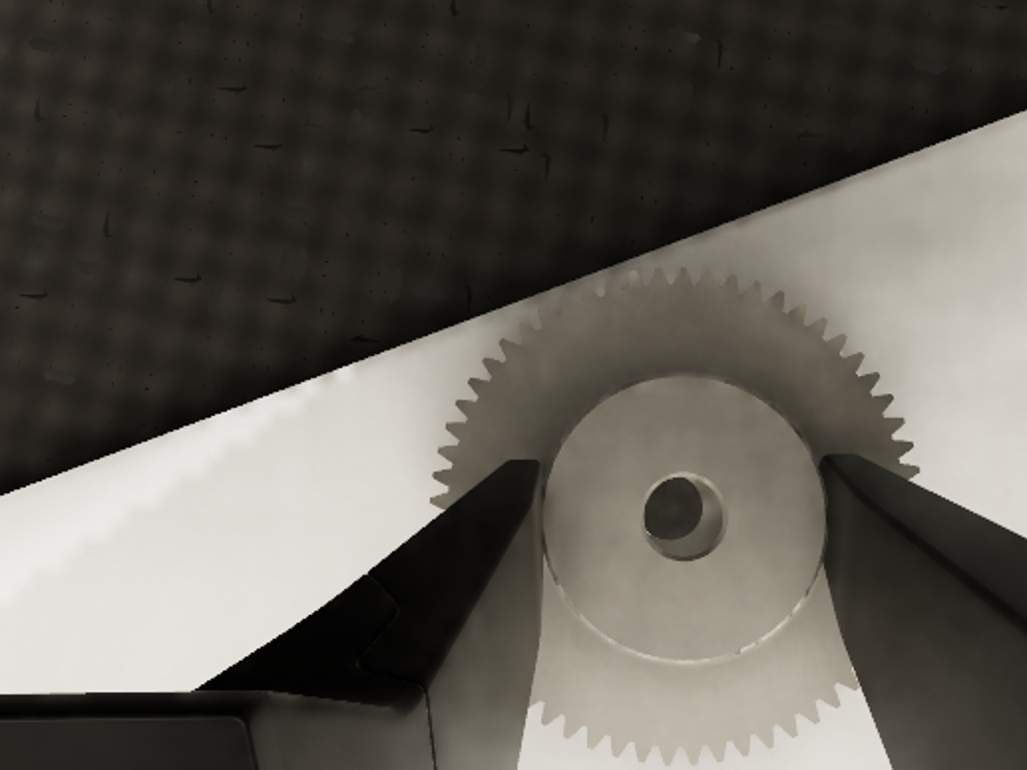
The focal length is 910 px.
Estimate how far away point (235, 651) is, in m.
0.141
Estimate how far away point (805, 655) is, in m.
0.114
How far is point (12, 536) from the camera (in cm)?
14.3
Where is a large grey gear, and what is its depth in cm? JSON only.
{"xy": [685, 639], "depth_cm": 10.4}
